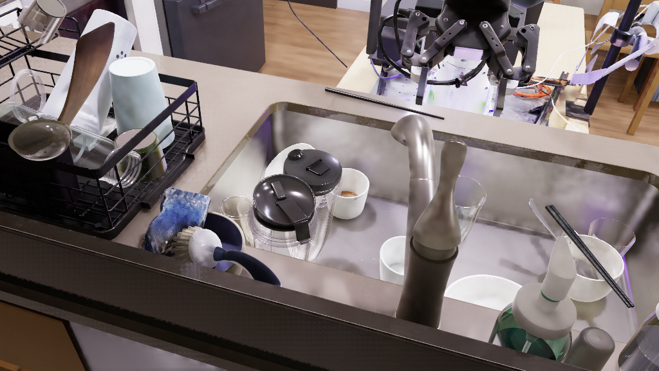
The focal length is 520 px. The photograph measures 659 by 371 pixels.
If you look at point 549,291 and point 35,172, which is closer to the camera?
point 549,291

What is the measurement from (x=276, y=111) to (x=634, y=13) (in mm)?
891

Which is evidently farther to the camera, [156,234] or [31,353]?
[31,353]

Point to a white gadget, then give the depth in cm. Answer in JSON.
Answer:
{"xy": [636, 52], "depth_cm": 120.4}

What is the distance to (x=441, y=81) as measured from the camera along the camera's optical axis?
73.9cm

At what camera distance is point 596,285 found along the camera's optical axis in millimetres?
847

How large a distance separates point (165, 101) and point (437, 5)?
1.475 feet

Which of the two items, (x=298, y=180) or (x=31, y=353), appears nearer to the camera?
(x=298, y=180)

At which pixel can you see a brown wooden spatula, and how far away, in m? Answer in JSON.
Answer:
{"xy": [101, 43], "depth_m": 0.590}

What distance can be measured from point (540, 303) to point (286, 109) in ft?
2.195

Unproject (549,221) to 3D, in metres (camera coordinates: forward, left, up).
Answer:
(1.026, -0.435, -0.072)

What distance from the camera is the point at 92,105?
792mm

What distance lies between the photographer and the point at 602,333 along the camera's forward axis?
1.793ft

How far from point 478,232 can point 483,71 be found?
0.402m

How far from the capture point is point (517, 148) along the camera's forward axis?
3.102ft

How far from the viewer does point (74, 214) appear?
0.748 m

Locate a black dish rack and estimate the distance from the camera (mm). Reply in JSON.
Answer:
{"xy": [105, 221], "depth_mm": 739}

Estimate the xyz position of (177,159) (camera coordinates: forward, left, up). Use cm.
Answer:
(85.8, 25.1, 4.3)

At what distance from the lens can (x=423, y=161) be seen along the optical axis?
0.596 m

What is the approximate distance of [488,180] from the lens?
1014 millimetres
